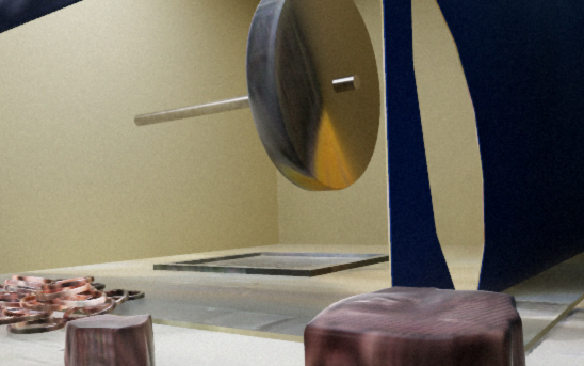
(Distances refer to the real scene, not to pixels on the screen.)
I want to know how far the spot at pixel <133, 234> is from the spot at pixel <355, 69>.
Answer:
approximately 0.235 m
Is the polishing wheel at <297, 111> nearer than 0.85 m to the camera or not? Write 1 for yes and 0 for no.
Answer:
1
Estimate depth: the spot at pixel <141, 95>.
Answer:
approximately 0.514 m
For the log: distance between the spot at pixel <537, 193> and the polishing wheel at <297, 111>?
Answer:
approximately 0.144 m
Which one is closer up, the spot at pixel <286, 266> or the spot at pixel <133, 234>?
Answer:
the spot at pixel <286, 266>
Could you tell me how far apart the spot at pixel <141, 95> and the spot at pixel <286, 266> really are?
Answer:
approximately 0.225 m
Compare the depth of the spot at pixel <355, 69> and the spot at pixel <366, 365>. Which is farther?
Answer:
the spot at pixel <355, 69>
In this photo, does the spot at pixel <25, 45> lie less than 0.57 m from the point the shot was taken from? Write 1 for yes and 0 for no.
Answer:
1
